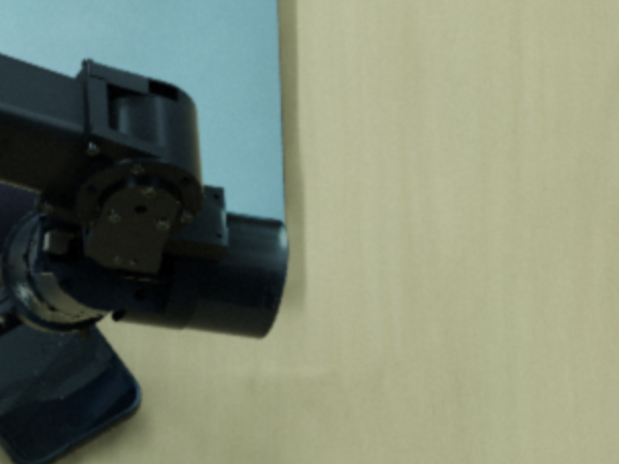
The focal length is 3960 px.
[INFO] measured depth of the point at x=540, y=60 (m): 2.30
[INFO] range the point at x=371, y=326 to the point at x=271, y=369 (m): 0.06
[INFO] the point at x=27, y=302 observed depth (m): 1.96
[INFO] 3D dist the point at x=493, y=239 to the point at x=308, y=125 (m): 0.13
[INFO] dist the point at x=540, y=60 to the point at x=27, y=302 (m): 0.45
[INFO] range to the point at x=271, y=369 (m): 2.15
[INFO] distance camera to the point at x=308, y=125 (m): 2.26
